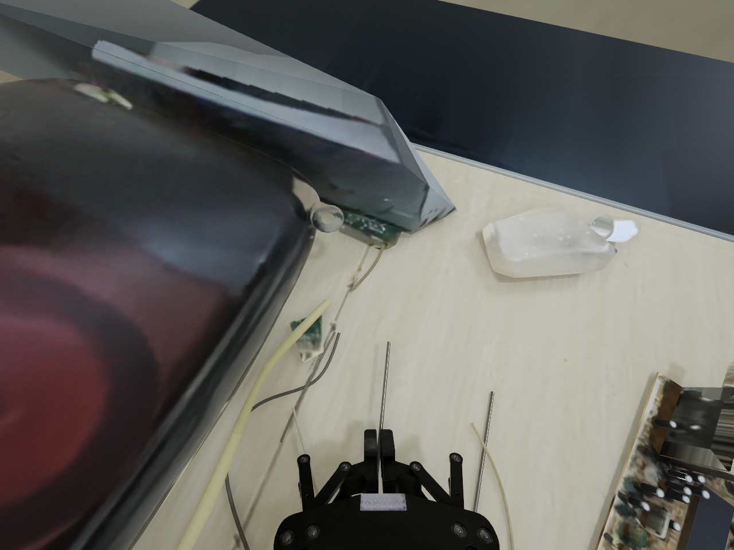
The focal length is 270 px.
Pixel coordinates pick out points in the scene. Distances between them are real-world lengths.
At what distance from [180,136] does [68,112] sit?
0.07 metres

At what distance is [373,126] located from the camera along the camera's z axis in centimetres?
16.6

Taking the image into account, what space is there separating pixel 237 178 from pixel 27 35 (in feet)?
0.70

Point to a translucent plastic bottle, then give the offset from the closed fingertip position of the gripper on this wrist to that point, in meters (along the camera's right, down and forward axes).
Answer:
[528,238], offset (0.135, -0.140, 0.061)

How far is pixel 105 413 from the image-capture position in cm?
11.8

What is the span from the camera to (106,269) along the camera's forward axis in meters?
0.12

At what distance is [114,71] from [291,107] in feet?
0.50

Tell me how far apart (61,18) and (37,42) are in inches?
2.13

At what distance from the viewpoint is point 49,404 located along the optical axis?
0.356ft

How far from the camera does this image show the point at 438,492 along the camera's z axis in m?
0.13

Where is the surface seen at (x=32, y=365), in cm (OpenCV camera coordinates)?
(-13.3, 3.6, 10.7)

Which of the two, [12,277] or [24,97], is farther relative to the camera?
[24,97]

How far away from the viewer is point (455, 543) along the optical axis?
10.6cm

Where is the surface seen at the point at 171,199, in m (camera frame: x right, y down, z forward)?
(-0.106, -0.041, 0.146)

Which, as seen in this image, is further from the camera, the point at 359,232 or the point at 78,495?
the point at 359,232

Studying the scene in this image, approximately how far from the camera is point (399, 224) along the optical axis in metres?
0.24

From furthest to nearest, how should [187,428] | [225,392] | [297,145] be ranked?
[297,145] > [225,392] > [187,428]

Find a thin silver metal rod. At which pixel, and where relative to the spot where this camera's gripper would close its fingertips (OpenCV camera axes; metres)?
[381, 425], offset (0.002, -0.008, 0.001)

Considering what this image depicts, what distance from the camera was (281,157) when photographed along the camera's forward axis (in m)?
0.21

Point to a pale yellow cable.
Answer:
(209, 501)
